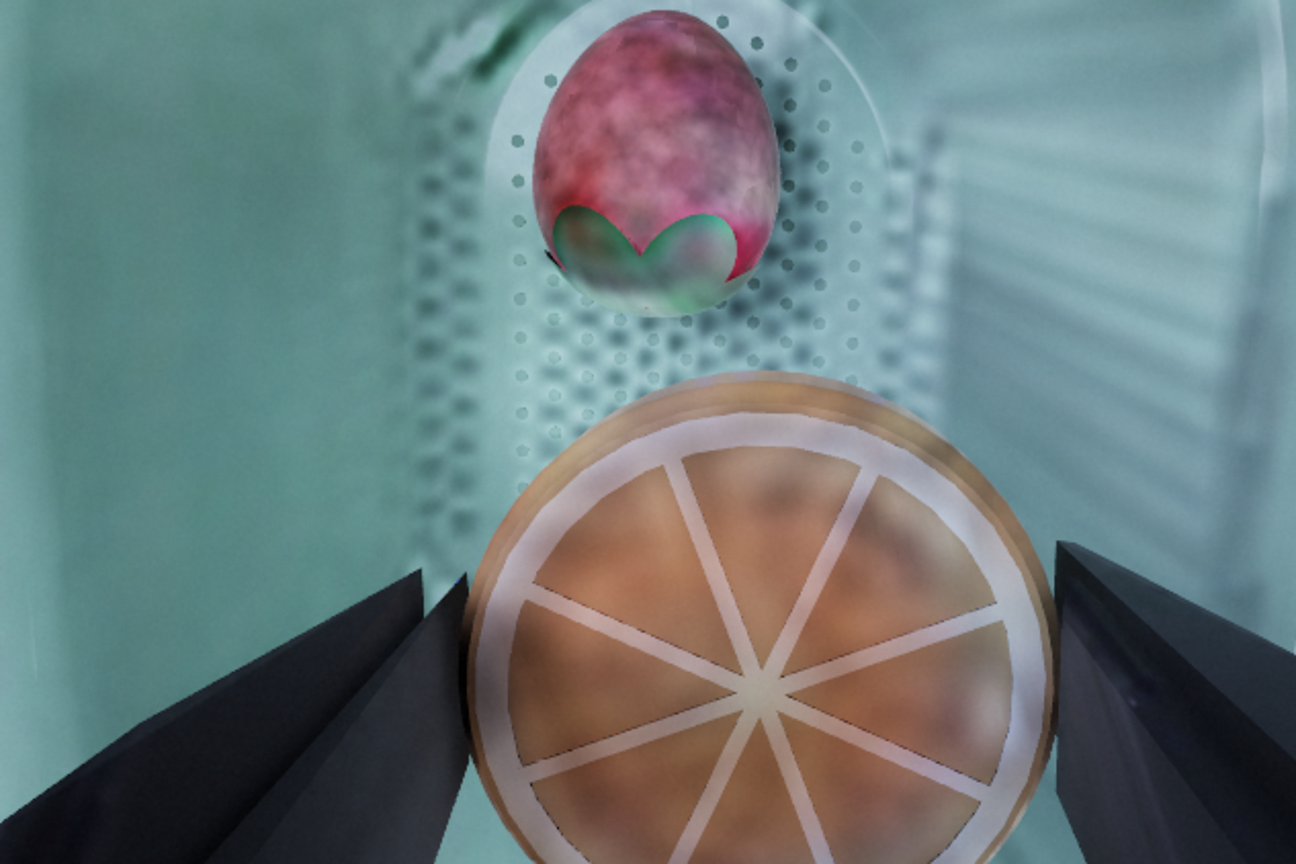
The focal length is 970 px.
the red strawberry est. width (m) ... 0.046
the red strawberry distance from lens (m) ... 0.172
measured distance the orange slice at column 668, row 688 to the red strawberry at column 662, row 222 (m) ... 0.102
